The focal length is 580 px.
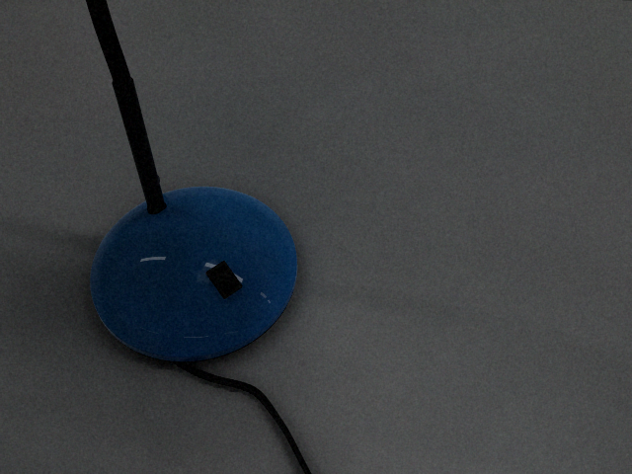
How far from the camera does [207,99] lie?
524mm

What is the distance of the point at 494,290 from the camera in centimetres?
40.7

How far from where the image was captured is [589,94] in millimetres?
523

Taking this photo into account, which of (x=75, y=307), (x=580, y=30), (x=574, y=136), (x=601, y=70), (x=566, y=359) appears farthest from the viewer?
(x=580, y=30)

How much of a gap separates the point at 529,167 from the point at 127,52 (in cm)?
38.6

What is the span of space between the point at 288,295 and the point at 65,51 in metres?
0.357

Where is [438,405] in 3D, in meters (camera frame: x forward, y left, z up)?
(0.360, -0.076, -0.104)

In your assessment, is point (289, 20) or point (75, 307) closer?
point (75, 307)

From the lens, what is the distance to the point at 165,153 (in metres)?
0.486

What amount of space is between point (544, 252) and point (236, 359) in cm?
23.3

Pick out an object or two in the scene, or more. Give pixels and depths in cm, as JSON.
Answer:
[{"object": "lamp power cord", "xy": [210, 378], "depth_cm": 36.6}, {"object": "blue lamp", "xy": [177, 281], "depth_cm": 36.8}]

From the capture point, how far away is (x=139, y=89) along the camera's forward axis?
533 mm

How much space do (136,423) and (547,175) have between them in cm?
35.5

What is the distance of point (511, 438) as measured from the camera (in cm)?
34.8

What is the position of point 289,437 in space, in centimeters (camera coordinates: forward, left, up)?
(33.9, 1.5, -11.7)

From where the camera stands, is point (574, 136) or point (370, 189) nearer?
point (370, 189)

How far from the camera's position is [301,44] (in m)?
0.568

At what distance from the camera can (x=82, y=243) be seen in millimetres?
433
